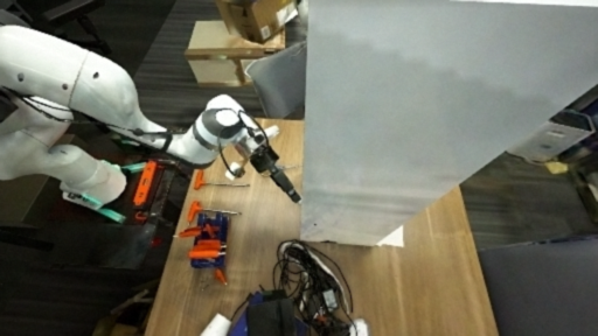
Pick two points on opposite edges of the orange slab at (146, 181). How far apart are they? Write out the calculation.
Real size: about 22.5 cm
Opposite edges: (137, 210), (155, 158)
Apparent size = sqrt((155 - 137)^2 + (210 - 158)^2) = 55 px
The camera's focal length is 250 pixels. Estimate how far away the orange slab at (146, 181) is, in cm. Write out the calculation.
Depth = focal length * real size / apparent size = 250 * 22.5 / 55 = 102.3 cm
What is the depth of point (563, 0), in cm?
19.1
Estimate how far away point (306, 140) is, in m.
0.373
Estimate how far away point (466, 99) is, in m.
0.278
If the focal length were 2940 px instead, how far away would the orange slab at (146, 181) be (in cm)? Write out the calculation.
Depth = focal length * real size / apparent size = 2940 * 22.5 / 55 = 1202.7 cm
